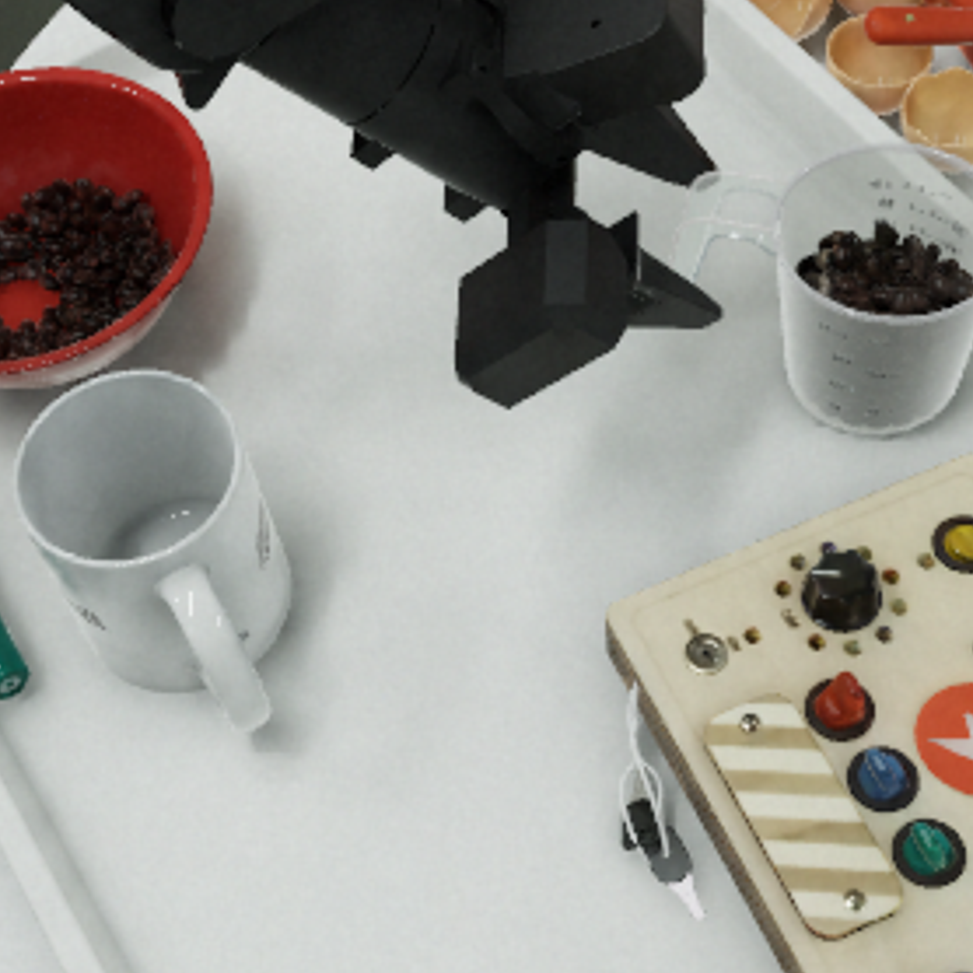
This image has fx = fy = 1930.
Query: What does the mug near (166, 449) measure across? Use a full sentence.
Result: From the image, the width of the mug near (166, 449) is estimated at 3.0 inches.
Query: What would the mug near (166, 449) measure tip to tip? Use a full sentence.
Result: The overall length of the mug near (166, 449) works out to 5.4 inches.
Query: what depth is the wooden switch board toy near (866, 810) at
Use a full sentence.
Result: In this image, the depth of the wooden switch board toy near (866, 810) is roughly 24.6 inches.
